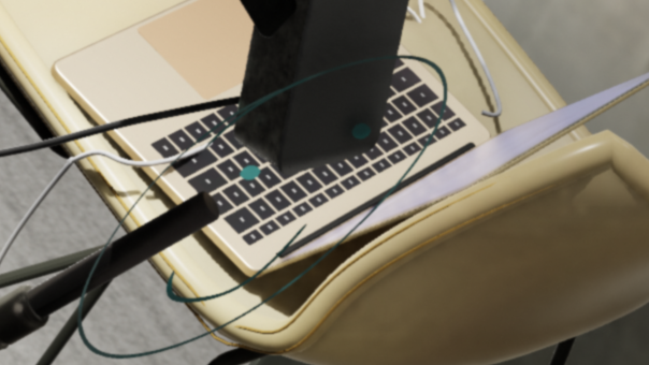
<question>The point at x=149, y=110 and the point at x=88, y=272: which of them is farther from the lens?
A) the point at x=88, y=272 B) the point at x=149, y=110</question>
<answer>B) the point at x=149, y=110</answer>
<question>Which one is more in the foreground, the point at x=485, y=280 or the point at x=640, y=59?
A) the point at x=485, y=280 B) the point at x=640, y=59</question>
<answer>A) the point at x=485, y=280</answer>
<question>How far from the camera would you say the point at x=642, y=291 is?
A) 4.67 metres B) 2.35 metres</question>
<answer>B) 2.35 metres</answer>
